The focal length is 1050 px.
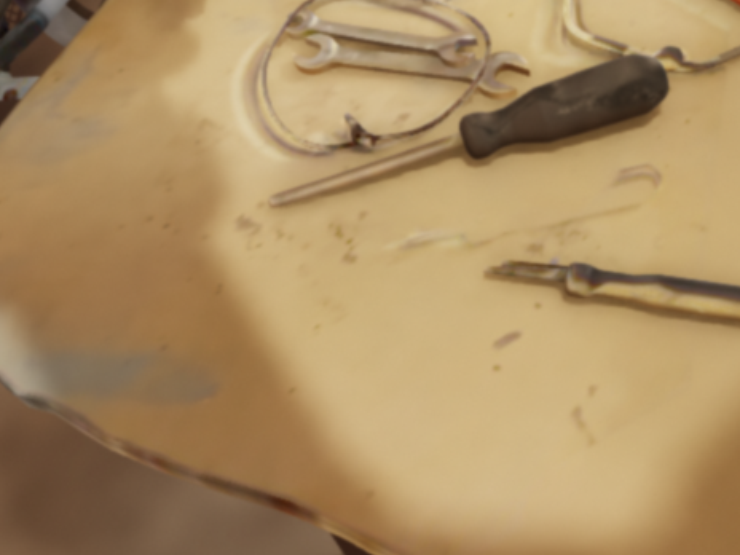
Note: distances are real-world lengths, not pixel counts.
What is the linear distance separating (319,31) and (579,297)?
0.217m

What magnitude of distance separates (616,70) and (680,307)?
0.385 ft

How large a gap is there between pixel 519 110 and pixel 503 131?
0.039 ft

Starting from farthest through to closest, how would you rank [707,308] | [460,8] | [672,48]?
[460,8] → [672,48] → [707,308]

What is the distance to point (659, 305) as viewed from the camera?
43.9 centimetres

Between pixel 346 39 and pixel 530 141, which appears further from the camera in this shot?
pixel 346 39

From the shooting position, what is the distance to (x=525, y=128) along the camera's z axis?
488 mm

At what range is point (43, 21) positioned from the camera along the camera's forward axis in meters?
1.257

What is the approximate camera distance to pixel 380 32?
1.820 feet

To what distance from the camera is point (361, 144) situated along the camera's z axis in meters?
0.518

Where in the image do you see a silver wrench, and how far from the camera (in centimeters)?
(442, 47), 53.8 centimeters

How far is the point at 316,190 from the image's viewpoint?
1.663 feet

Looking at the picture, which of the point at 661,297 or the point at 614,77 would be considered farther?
the point at 614,77

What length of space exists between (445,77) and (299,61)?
80 mm

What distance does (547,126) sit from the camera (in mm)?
486

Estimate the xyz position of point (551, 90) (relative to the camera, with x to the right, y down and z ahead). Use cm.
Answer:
(8.4, -8.7, 48.7)

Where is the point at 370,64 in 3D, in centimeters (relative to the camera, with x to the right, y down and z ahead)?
(0.0, -11.1, 54.8)

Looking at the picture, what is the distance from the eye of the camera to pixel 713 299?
430 millimetres
